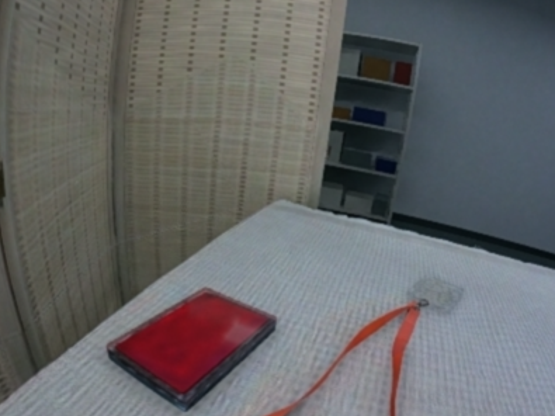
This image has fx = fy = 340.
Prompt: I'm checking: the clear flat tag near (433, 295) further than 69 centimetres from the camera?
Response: no

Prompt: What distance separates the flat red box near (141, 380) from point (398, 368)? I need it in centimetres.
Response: 20.5

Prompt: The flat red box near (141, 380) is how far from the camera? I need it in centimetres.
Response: 21.1

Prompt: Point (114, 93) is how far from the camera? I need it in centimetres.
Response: 71.2

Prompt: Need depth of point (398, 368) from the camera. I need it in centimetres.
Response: 25.0

